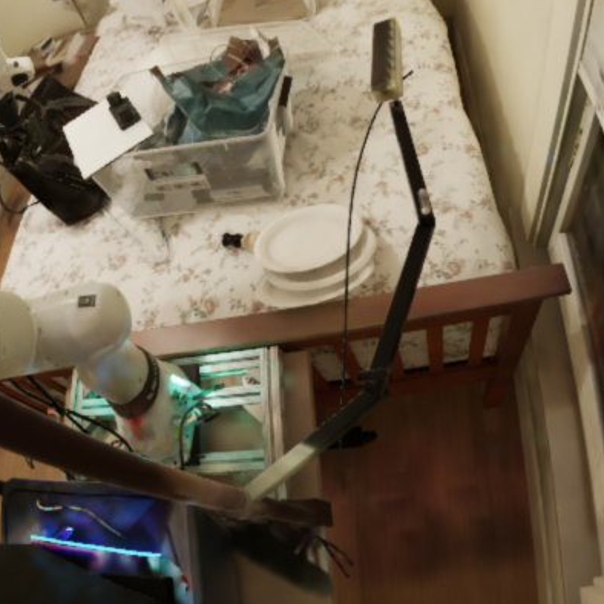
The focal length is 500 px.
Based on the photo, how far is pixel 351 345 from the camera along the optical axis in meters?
1.114

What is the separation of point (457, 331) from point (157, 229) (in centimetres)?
84.3

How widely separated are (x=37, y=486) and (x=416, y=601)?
1240 millimetres

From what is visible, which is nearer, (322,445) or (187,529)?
(322,445)

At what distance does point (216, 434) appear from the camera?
3.222 ft

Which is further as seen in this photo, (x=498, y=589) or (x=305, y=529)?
(x=498, y=589)

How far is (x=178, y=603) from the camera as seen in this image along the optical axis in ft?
2.054

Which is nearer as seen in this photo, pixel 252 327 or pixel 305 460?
pixel 305 460

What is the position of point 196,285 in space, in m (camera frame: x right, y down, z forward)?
(-0.254, -0.036, 1.198)

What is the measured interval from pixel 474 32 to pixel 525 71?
3.104 ft

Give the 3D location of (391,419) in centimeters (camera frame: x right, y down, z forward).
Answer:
(30.7, 41.8, 172.7)

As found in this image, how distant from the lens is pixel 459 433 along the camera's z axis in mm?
1640

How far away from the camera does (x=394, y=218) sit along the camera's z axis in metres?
1.134

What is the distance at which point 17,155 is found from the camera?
128.4 cm

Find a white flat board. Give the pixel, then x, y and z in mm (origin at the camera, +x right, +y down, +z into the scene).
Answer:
(108, 140), at (-504, -388, 1165)

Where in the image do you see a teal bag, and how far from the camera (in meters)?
(239, 83), 1.116 meters

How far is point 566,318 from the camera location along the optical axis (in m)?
1.107

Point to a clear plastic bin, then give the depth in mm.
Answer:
[149,196], 1280 mm

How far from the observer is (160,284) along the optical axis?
124.0 centimetres

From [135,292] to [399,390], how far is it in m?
0.746
